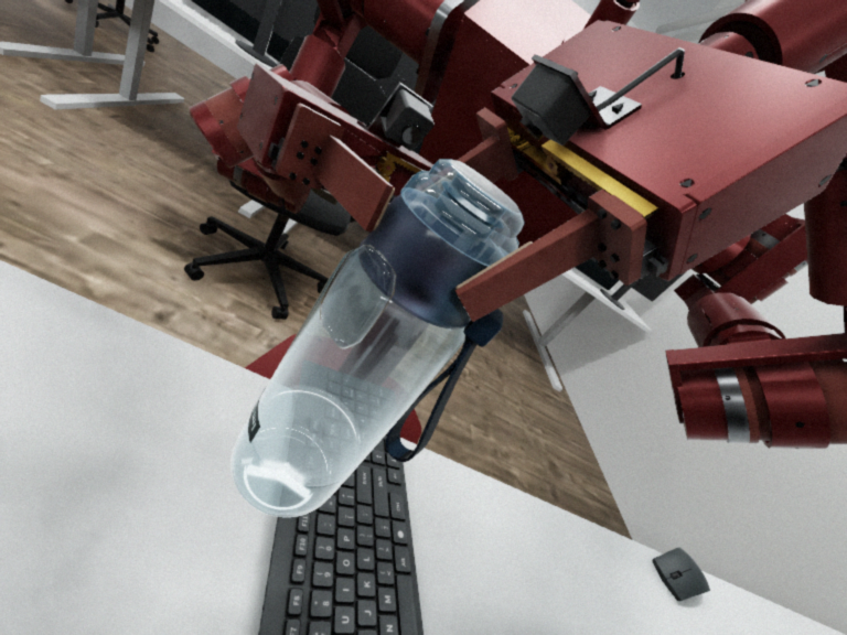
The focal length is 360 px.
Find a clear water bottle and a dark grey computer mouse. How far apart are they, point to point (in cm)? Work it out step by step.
Clear water bottle: at (295, 440), depth ≈ 21.6 cm
Dark grey computer mouse: at (669, 571), depth ≈ 56.2 cm
Gap across the image ≈ 55.6 cm
Depth gap = 56.2 - 21.6 = 34.6 cm
Total distance = sqrt(gap across the image^2 + depth gap^2) = sqrt(55.6^2 + 34.6^2) = 65.5 cm
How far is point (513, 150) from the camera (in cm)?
21.6
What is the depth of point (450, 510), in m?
0.434
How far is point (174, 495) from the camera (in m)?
0.293
